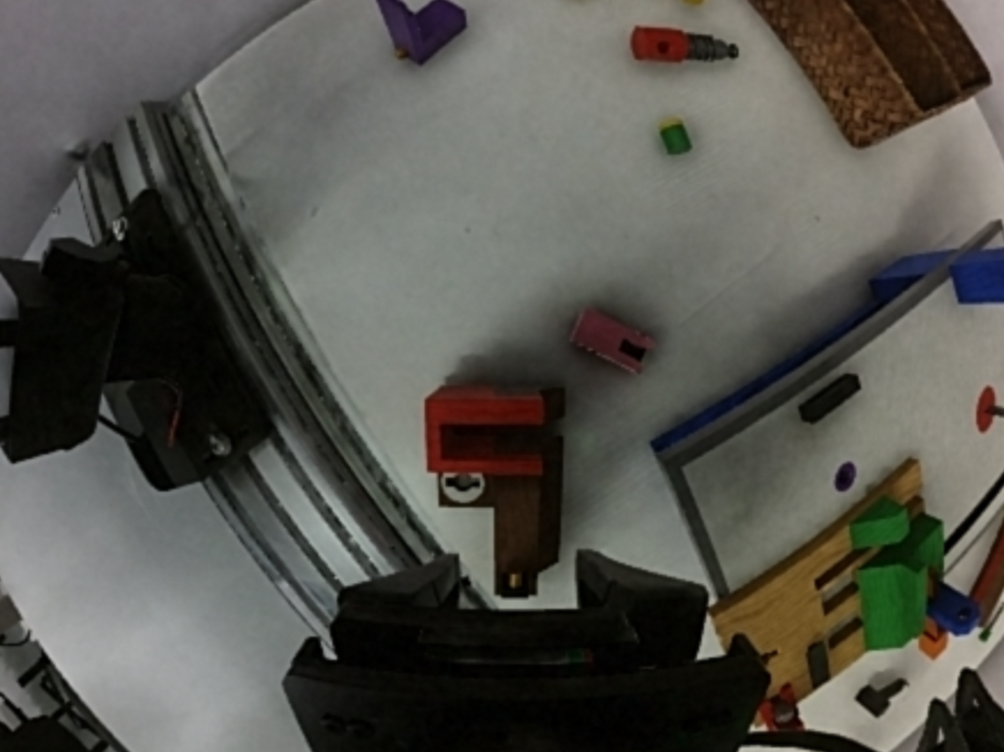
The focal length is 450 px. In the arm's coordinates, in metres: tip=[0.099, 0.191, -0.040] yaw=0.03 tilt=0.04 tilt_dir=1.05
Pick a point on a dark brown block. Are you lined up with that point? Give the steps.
Dark brown block: at (518, 561)
Where the gripper would land: (519, 515)
Gap right in the picture: about -0.001 m
Gap up in the picture: about -0.028 m
Picture right, in the arm's axes = (cos(yaw), sin(yaw)) = (cos(0.03), sin(0.03)) = (1.000, 0.030)
Picture up, in the arm's axes = (-sin(yaw), cos(yaw)) = (-0.030, 1.000)
Move = gap right * picture right + gap up * picture up = -0.001 * (1.000, 0.030) + (-0.028) * (-0.030, 1.000) = (0.000, -0.028) m
New position = tip + move = (0.099, 0.191) + (0.000, -0.028) = (0.099, 0.163) m
Distance to move = sqrt(0.000^2 + (-0.028)^2) = 0.028 m
Lined up (within 0.02 m)? 0.028 >= 0.02, so no
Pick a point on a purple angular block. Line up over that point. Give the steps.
Purple angular block: at (439, 31)
Where the gripper would land: (519, 515)
Gap right in the picture: about -0.047 m
Gap up in the picture: about 0.286 m
Picture right, in the arm's axes = (cos(yaw), sin(yaw)) = (cos(0.03), sin(0.03)) = (1.000, 0.030)
Picture up, in the arm's axes = (-sin(yaw), cos(yaw)) = (-0.030, 1.000)
Move = gap right * picture right + gap up * picture up = -0.047 * (1.000, 0.030) + 0.286 * (-0.030, 1.000) = (-0.056, 0.285) m
New position = tip + move = (0.099, 0.191) + (-0.056, 0.285) = (0.043, 0.476) m
Distance to move = sqrt((-0.056)^2 + 0.285^2) = 0.290 m
Lined up to begin with (within 0.02 m)? 0.290 >= 0.02, so no
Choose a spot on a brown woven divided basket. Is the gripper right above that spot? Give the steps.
Brown woven divided basket: at (857, 38)
Where the gripper would land: (519, 515)
Gap right in the picture: about 0.223 m
Gap up in the picture: about 0.298 m
Picture right, in the arm's axes = (cos(yaw), sin(yaw)) = (cos(0.03), sin(0.03)) = (1.000, 0.030)
Picture up, in the arm's axes = (-sin(yaw), cos(yaw)) = (-0.030, 1.000)
Move = gap right * picture right + gap up * picture up = 0.223 * (1.000, 0.030) + 0.298 * (-0.030, 1.000) = (0.214, 0.305) m
New position = tip + move = (0.099, 0.191) + (0.214, 0.305) = (0.313, 0.496) m
Distance to move = sqrt(0.214^2 + 0.305^2) = 0.373 m
Lined up (within 0.02 m)? 0.373 >= 0.02, so no
